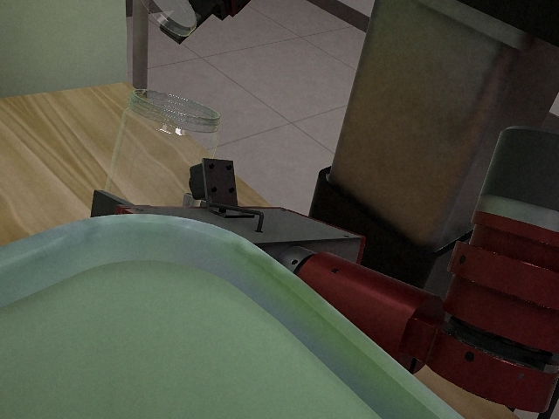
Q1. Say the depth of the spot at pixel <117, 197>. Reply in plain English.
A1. I'd say 16.4 inches.

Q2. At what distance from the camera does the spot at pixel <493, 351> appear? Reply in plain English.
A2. The spot at pixel <493, 351> sits about 10.2 inches away.

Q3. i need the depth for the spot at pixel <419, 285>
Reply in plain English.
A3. 23.5 inches or so.

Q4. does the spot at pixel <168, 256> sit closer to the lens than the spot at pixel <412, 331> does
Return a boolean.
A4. True

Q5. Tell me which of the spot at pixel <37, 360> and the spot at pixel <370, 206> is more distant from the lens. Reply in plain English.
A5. I'd go with the spot at pixel <370, 206>.

